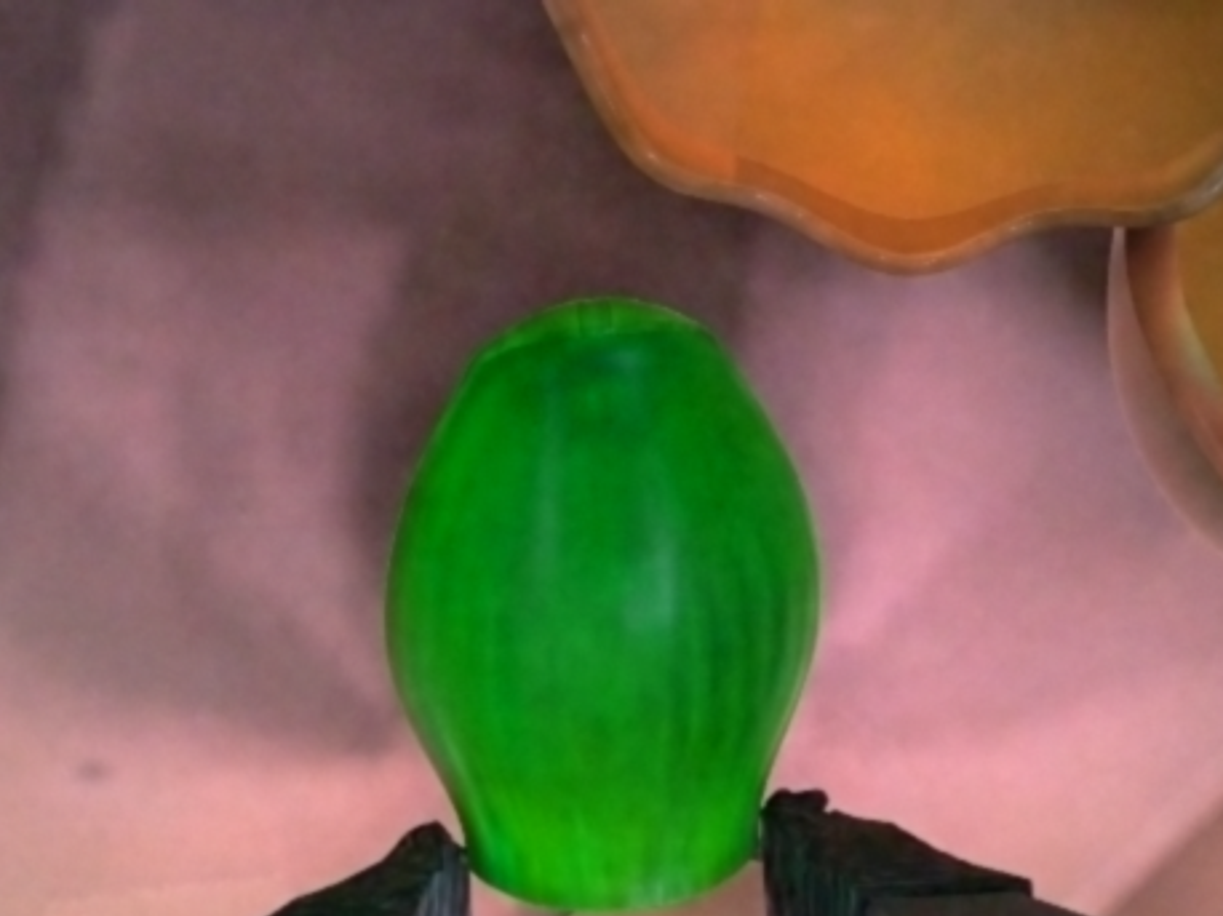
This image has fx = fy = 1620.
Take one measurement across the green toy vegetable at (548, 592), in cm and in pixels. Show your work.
Physical size ≈ 3.5 cm
Opposite edges: (390, 553), (814, 659)
Apparent size = √((814 - 390)² + (659 - 553)²) = 437 px
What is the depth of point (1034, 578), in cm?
14.7
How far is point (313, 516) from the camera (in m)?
0.134
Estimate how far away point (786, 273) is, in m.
0.122
